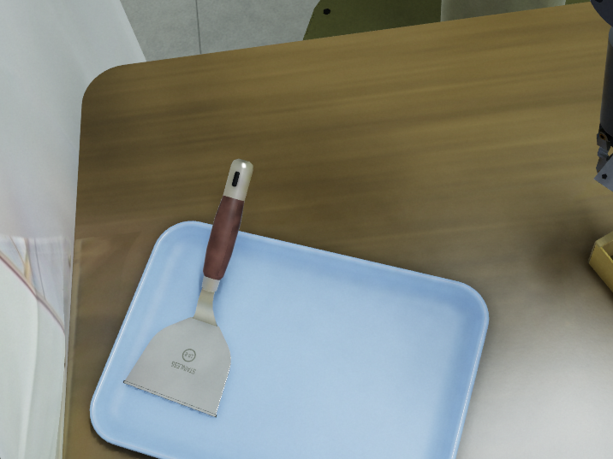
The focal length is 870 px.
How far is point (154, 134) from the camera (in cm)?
89.5
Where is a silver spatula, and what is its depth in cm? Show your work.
Pixel: (189, 376)
Edges: (169, 399), (246, 195)
Apparent size = sqrt((246 - 169)^2 + (399 - 195)^2) = 218 px
Actual size ≈ 19.4 cm
Distance from the camera = focal length * actual size / apparent size = 870 * 19.4 / 218 = 77.4 cm
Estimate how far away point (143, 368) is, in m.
0.782
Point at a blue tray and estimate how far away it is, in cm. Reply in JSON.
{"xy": [370, 436], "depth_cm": 73.0}
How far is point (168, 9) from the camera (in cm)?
193.9
